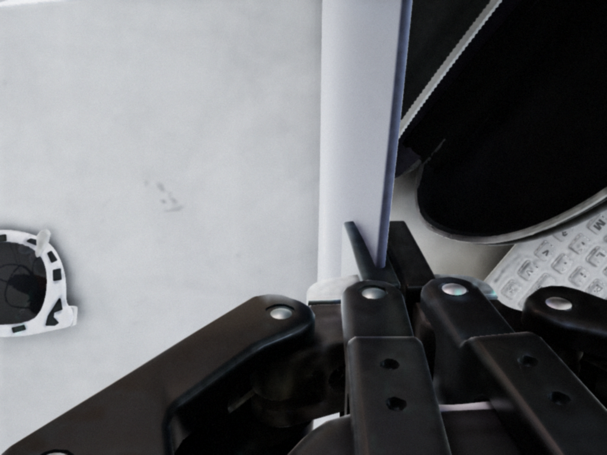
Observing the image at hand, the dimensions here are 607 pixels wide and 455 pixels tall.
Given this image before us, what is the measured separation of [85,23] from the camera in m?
0.26

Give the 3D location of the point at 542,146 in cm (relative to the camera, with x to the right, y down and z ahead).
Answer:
(8.3, -2.8, 23.4)

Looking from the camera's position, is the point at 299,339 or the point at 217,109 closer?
the point at 299,339

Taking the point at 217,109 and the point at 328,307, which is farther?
the point at 217,109

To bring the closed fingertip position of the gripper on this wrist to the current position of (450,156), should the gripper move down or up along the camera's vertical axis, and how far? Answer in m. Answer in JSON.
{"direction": "up", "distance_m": 0.033}

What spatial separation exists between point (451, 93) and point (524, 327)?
12.7 cm

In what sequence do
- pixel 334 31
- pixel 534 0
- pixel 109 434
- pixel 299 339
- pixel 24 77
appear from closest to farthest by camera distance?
pixel 109 434, pixel 299 339, pixel 334 31, pixel 534 0, pixel 24 77

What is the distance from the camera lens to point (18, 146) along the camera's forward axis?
0.27 metres

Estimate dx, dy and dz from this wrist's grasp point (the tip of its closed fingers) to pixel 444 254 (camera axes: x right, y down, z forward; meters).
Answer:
(0.039, 0.004, 0.097)

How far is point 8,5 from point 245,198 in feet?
0.39

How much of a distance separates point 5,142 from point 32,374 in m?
0.11

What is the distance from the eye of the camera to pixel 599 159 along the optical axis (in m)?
0.22

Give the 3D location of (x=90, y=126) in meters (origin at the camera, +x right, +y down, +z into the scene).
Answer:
(-0.087, -0.041, 0.273)

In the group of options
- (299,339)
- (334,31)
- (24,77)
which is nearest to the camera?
(299,339)

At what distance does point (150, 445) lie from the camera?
88 millimetres

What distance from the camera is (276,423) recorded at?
122 millimetres

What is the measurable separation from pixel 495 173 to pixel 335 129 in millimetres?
75

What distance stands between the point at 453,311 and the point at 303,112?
0.563ft

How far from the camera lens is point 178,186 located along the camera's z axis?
0.29 meters

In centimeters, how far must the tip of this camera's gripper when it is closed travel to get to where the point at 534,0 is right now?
11.4

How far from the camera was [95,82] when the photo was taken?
266 millimetres

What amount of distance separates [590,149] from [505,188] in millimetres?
30

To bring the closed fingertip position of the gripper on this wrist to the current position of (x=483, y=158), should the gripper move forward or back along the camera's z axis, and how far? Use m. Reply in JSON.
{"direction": "forward", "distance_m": 0.069}

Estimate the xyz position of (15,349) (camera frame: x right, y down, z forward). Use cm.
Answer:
(-13.4, 5.7, 31.2)

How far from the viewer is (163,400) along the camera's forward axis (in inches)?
3.80

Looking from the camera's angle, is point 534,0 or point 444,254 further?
point 444,254

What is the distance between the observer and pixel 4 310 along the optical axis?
0.916ft
